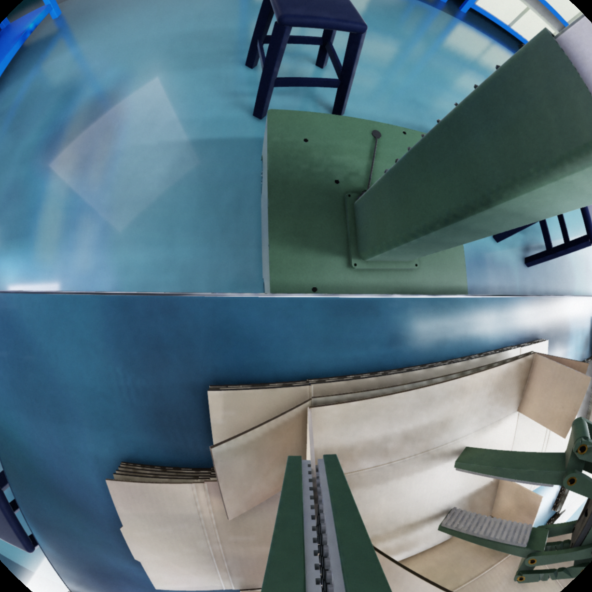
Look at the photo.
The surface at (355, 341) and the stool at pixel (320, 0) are 39.9 inches apart.
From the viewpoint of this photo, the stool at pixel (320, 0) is 19.7 inches away.
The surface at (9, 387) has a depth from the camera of 4.2 inches.
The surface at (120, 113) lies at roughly 32.0 inches from the camera.
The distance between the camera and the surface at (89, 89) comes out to 30.7 inches.
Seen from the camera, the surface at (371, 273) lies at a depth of 24.2 inches.
